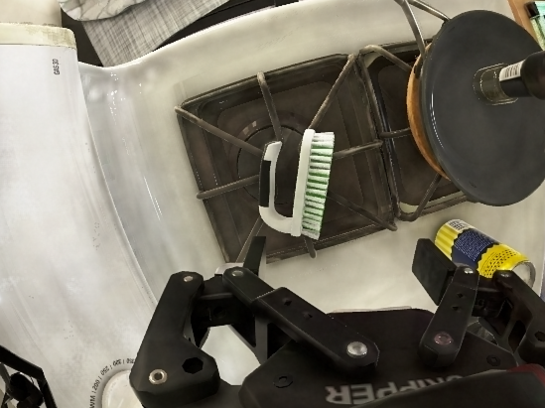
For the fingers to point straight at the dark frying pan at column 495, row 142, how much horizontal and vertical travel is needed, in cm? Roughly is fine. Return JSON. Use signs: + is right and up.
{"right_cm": 21, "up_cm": 6}
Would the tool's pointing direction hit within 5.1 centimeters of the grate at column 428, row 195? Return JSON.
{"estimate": false}
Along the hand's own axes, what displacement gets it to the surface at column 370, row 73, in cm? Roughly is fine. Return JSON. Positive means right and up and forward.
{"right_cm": 7, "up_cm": 13, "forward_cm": 20}
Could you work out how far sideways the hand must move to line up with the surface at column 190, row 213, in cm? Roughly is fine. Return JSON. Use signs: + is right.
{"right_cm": -15}
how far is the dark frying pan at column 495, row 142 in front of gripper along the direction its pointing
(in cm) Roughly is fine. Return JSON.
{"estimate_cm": 12}
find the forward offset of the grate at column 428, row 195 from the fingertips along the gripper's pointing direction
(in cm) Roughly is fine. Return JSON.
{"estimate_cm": 14}
